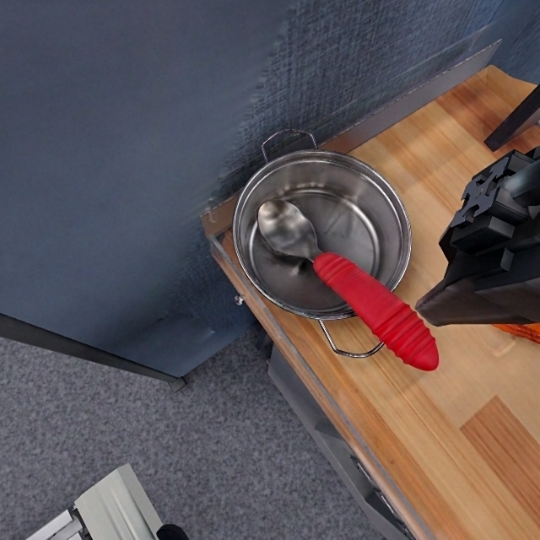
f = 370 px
Q1. how far away is the spoon at (378, 299) from the surface at (466, 388)
Measure in inches.
A1. 3.3in.

Q2. What depth does the camera see the spoon at (378, 299) at? Measure in inches.
A2. 7.4in.

Q3. In this image, which is closer: the surface at (209, 435) or the surface at (466, 388)?
A3. The surface at (466, 388).

Q4. What is the distance between the camera and the surface at (417, 147)? Measure in inches.
A4. 10.7in.

Q5. How far is the surface at (57, 535) from me, looking through this camera? Measure in inches.
A5. 8.0in.

Q6. Along the optical axis, what's the offset from the surface at (460, 246) to the surface at (531, 405)? Measure in inches.
A6. 5.7in.

